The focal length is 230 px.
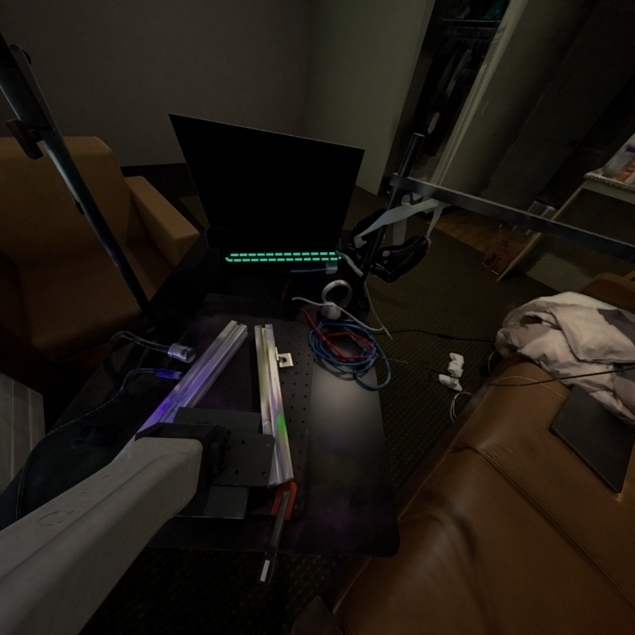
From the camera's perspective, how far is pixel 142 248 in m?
1.236

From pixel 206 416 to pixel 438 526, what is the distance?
65.3 cm

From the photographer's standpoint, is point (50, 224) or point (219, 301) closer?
point (219, 301)

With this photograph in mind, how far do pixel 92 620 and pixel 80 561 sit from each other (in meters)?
1.144

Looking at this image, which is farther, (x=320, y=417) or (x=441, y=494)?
(x=441, y=494)

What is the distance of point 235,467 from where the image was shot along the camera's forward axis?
345mm

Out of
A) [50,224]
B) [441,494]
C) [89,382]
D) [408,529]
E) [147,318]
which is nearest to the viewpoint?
[89,382]

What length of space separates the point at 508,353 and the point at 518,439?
627 millimetres

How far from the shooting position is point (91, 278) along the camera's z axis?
3.425ft

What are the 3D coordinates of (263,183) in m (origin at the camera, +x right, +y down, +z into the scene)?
(-0.124, -0.308, 0.526)

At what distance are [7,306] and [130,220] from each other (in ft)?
2.028

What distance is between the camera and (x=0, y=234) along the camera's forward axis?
3.062ft

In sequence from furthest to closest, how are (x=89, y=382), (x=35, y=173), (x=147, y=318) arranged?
(x=35, y=173) > (x=147, y=318) > (x=89, y=382)

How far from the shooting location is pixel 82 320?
892 mm

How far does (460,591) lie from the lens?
1.655ft

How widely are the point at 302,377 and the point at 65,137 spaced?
1.493 m

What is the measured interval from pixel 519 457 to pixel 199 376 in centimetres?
97.5

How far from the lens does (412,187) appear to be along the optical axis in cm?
44.8

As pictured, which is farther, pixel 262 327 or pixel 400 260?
pixel 400 260

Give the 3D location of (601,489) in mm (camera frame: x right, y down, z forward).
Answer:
(872, 528, 704)

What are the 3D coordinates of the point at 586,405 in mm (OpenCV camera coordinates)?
(1012, 333, 864)

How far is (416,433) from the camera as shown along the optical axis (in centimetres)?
119.6

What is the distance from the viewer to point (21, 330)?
81.0cm
